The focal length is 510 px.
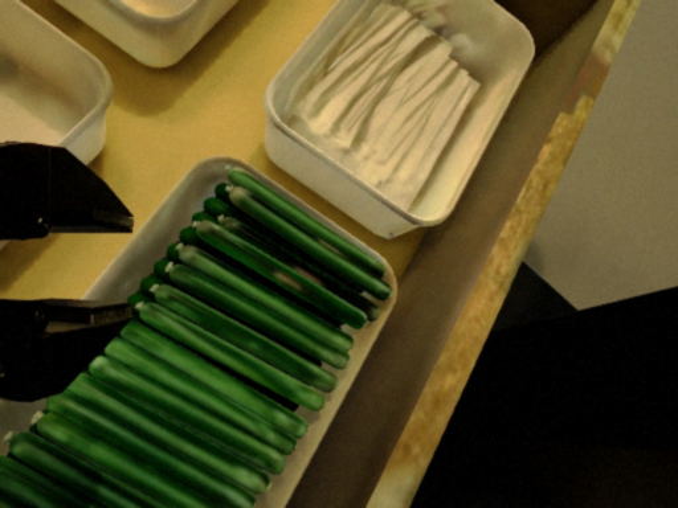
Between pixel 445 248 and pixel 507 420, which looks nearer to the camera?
pixel 445 248

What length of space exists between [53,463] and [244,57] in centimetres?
32.9

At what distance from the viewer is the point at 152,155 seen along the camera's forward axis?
0.385 meters

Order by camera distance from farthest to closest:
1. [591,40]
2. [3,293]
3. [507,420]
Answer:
[507,420] → [591,40] → [3,293]

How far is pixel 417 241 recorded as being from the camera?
434 millimetres

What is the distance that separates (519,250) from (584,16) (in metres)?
0.255

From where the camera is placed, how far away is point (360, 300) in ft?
1.084

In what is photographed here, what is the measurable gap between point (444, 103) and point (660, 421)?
29.2cm

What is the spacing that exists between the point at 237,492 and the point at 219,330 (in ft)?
0.284

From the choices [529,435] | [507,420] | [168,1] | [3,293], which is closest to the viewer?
[3,293]

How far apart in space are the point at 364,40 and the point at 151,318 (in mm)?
298

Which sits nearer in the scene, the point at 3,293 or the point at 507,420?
the point at 3,293

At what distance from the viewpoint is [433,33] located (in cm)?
47.1

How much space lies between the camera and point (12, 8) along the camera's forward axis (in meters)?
0.315

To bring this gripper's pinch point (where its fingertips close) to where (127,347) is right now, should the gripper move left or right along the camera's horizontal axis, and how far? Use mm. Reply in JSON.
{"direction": "left", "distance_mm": 36}

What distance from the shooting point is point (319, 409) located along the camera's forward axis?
11.86 inches

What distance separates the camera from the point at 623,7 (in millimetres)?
369

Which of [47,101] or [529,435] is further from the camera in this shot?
[529,435]

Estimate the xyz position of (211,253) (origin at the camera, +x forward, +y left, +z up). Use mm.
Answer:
(317, 79, 0)

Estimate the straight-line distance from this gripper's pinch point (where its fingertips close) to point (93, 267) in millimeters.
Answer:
210

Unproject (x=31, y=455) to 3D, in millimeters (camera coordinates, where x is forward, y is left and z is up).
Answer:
(242, 145, -95)

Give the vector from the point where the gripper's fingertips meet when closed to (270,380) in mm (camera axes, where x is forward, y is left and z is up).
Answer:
(134, -38, -68)

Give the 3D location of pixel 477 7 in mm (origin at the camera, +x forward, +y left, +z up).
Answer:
(442, -119, 212)

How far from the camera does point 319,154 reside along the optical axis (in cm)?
34.4

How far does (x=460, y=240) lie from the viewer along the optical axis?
0.340 meters

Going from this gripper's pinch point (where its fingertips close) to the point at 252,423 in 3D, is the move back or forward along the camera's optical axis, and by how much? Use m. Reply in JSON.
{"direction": "forward", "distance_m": 0.123}

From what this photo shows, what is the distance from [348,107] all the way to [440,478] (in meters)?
0.550
